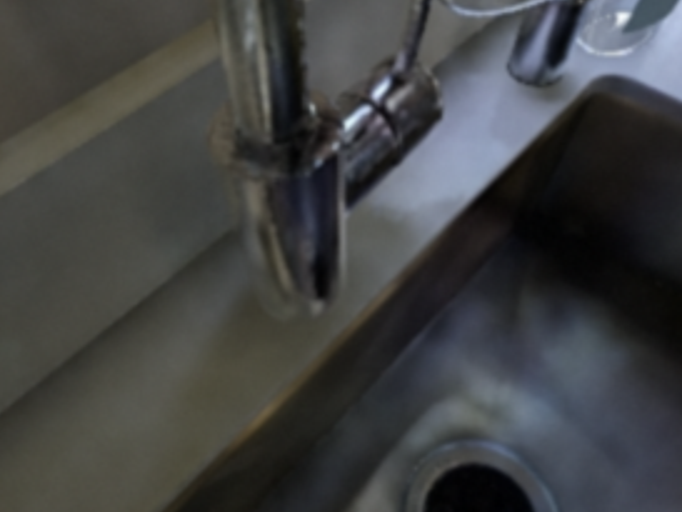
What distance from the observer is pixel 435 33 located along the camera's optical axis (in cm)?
36.4

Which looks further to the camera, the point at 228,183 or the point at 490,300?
the point at 490,300

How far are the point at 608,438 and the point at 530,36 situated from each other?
31.4 cm

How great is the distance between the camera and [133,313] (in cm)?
27.0

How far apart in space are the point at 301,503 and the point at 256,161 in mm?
288

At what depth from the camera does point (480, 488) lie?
1.303 ft

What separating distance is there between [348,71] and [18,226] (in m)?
0.201

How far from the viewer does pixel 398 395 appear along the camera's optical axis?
407 millimetres

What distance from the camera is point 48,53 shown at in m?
0.196

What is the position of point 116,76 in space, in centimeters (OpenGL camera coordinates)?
(-9.9, 7.6, -22.1)

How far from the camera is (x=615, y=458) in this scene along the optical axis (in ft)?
1.244

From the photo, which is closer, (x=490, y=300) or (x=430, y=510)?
(x=430, y=510)

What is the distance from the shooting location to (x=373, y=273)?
11.10 inches

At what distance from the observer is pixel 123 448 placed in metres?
0.227

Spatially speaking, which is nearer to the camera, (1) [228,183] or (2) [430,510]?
(1) [228,183]

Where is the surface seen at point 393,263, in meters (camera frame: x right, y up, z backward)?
(0.030, -0.008, -0.286)

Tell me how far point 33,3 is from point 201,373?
0.556 ft
